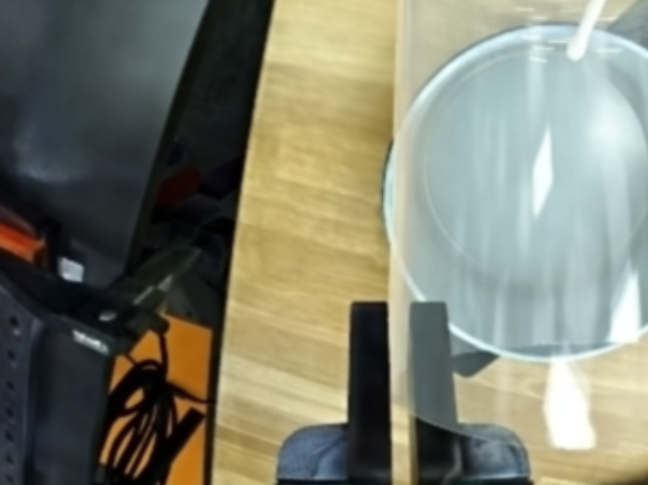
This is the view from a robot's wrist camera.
is the camera less than 3 cm away from the clear container @ x=596, y=251

No

How far off is the spot at x=368, y=11 from the spot at x=7, y=195? Measure in cm.

20.1

Give me the range from the camera to the spot at x=107, y=314. Measure in cm.

22.9

